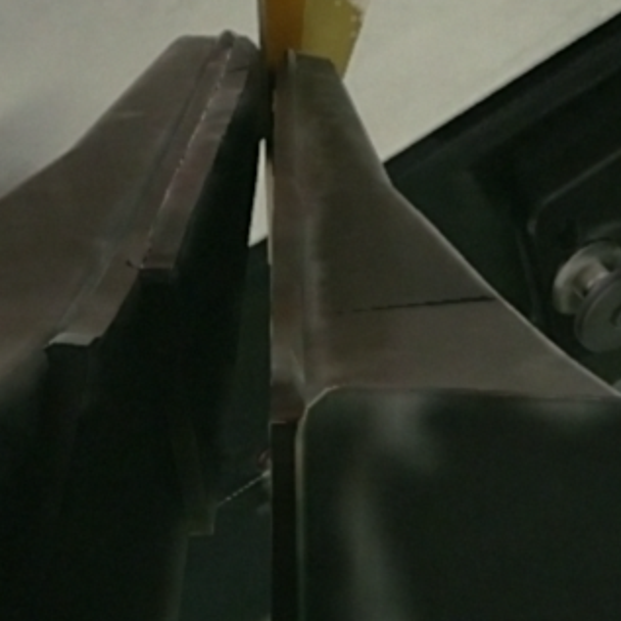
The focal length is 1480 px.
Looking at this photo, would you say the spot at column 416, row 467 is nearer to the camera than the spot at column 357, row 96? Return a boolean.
true
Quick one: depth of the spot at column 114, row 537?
3.6 in
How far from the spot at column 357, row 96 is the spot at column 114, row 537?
10.4 in
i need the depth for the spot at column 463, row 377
3.0 in
